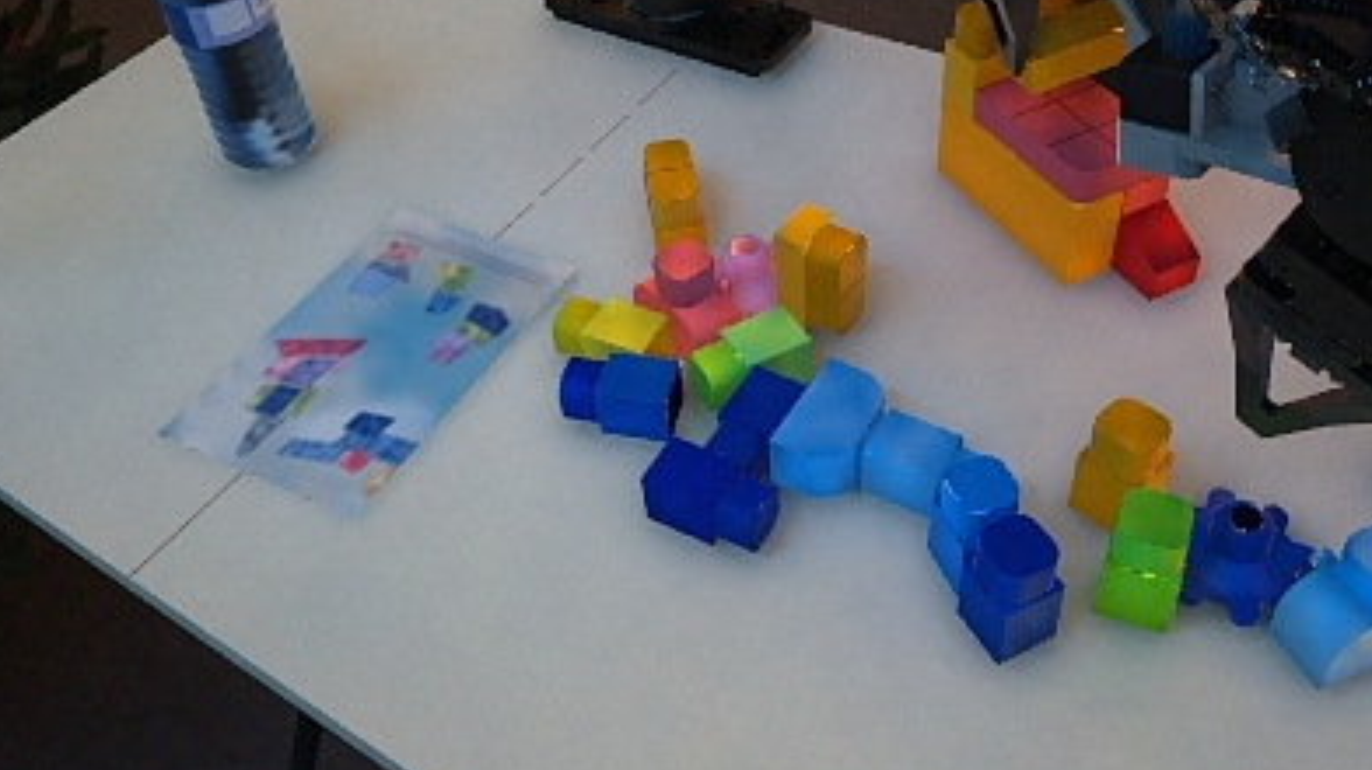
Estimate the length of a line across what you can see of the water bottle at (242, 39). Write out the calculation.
Physical size ≈ 6.1 cm
Edge pixels: (186, 59), (279, 27)
Size in the image = √((279 - 186)² + (59 - 27)²) = 98 px
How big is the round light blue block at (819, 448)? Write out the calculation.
Physical size ≈ 6.8 cm
Edge pixels: (801, 493), (852, 367)
Size in the image = √((852 - 801)² + (493 - 367)²) = 136 px
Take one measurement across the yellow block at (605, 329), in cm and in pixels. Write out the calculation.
Physical size ≈ 6.4 cm
Edge pixels: (553, 329), (672, 329)
Size in the image = 672 - 553 = 119 px
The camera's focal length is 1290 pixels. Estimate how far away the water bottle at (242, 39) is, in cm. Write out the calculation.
Distance = focal length × physical size / size in the image = 1290 × 6.1 / 98 = 80.3 cm
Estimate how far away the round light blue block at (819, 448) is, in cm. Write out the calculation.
Distance = focal length × physical size / size in the image = 1290 × 6.8 / 136 = 64.5 cm
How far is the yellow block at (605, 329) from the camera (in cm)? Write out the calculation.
Distance = focal length × physical size / size in the image = 1290 × 6.4 / 119 = 69.4 cm
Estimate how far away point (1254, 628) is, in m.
0.557
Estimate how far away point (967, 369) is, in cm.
68.2
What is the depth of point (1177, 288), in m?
0.708
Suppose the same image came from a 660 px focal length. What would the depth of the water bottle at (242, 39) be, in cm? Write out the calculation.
Distance = focal length × physical size / size in the image = 660 × 6.1 / 98 = 41.1 cm
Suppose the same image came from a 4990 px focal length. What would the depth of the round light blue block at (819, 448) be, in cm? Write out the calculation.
Distance = focal length × physical size / size in the image = 4990 × 6.8 / 136 = 249.5 cm
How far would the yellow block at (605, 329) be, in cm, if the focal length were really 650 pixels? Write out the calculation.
Distance = focal length × physical size / size in the image = 650 × 6.4 / 119 = 35.0 cm
